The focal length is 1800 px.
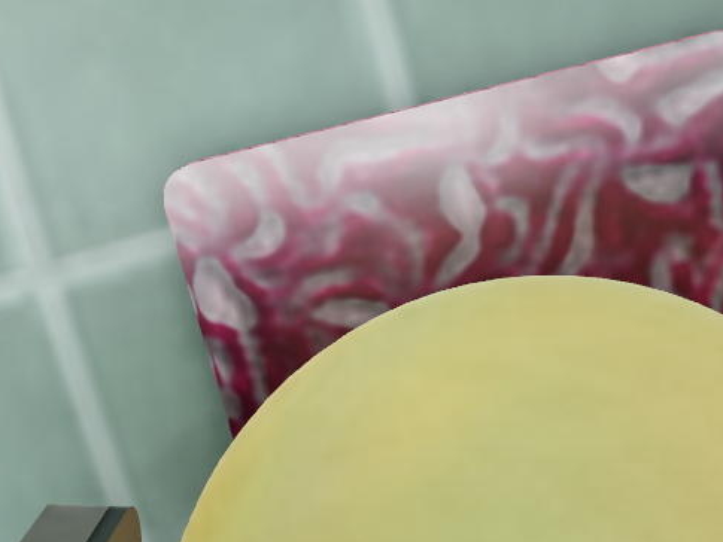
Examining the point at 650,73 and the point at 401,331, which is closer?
the point at 401,331

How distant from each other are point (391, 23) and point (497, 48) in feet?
0.033

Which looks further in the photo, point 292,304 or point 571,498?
point 292,304

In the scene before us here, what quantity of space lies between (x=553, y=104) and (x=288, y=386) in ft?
0.136

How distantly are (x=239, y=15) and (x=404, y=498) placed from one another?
62 mm

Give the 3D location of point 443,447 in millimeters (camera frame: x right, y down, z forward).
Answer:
(6, 12, 123)

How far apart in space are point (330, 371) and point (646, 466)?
0.027 metres

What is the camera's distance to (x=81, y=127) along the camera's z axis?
172 millimetres

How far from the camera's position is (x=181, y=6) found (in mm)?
169

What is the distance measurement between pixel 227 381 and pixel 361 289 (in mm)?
16

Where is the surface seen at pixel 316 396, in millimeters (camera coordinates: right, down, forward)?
(-3, 9, 134)

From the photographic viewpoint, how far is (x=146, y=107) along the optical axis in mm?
171

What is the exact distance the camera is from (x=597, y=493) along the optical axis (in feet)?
0.391

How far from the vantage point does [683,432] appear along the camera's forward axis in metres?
0.123

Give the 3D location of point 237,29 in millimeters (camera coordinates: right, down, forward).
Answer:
(-12, -23, 168)

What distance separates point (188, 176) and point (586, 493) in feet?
0.210

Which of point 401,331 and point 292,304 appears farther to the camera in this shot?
point 292,304

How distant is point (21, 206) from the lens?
0.573ft

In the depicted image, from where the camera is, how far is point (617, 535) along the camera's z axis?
0.386 ft

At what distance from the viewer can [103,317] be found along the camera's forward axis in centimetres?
17.6

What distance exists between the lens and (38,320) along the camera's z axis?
0.177 meters
